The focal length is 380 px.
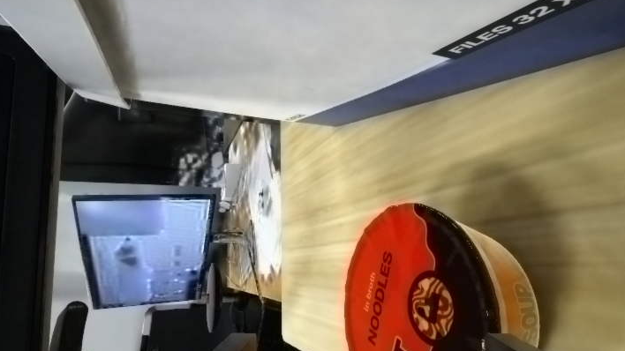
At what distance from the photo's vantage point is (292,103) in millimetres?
398

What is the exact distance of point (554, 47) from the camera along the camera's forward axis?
20.9 centimetres

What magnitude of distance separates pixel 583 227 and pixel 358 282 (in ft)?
0.507

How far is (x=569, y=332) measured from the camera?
214mm

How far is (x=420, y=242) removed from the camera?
0.236 metres

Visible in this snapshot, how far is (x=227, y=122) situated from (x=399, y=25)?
1764 mm

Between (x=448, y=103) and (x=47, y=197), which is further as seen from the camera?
(x=47, y=197)

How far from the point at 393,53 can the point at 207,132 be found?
74.6cm

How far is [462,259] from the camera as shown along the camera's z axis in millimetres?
204

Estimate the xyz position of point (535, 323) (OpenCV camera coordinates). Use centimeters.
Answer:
(12.9, 8.5, 20.8)

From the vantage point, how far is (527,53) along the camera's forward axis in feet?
0.724

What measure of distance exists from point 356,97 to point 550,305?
0.736 feet

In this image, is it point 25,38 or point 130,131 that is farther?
point 130,131

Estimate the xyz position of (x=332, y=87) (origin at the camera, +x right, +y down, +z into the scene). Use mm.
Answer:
(18, -72, 321)

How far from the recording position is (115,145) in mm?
755

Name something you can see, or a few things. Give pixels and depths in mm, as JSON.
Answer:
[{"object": "instant noodle container", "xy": [413, 344], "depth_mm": 229}, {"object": "white cardboard", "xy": [48, 25], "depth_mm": 232}]

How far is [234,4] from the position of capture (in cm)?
19.7

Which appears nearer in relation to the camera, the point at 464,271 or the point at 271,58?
the point at 464,271
